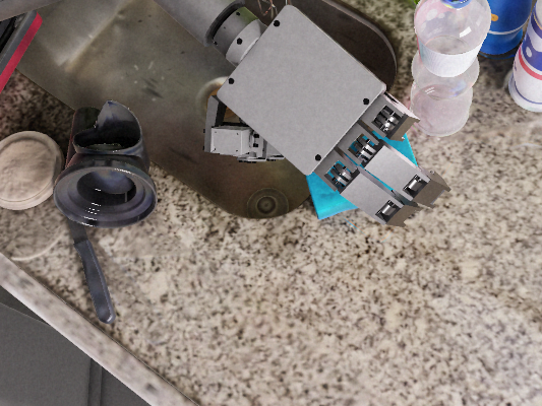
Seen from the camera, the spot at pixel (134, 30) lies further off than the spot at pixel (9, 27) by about 18.3 cm.
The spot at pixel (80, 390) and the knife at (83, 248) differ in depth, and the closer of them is the knife at (83, 248).
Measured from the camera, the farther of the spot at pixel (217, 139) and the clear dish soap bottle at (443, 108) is the clear dish soap bottle at (443, 108).
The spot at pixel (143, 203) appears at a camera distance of 73.4 cm.
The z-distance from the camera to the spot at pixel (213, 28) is 57.4 cm.
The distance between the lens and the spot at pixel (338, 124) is 55.3 cm.
